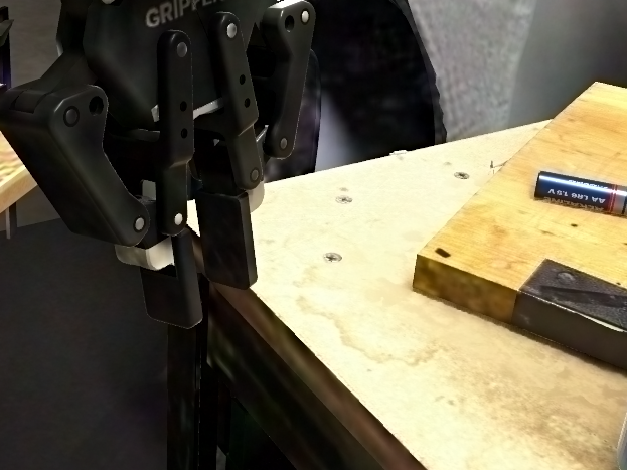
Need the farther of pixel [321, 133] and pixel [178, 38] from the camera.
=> pixel [321, 133]
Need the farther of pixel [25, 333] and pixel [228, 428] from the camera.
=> pixel [25, 333]
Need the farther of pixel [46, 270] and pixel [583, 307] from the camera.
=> pixel [46, 270]
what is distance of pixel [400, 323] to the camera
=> 46.4 cm
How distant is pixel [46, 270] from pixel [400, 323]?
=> 174.5 cm
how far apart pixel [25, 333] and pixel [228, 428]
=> 139.2 cm
